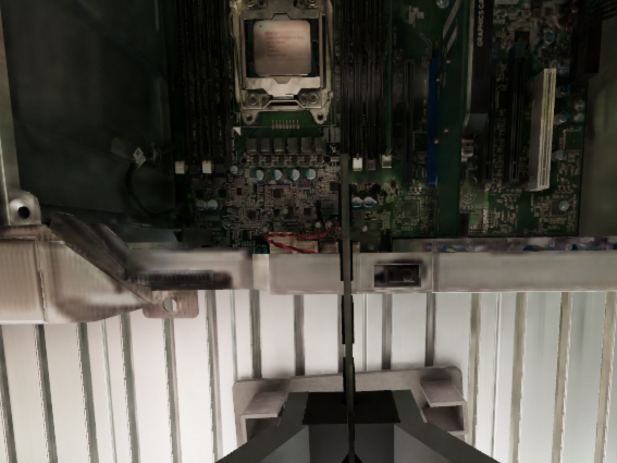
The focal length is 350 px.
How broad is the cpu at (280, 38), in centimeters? For the cpu at (280, 38), the width is 4.4 cm.
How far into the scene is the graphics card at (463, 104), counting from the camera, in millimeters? The graphics card at (463, 104) lies at roughly 202 mm from the camera.
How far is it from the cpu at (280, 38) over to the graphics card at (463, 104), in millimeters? From the cpu at (280, 38) to the graphics card at (463, 104) it is 152 mm.
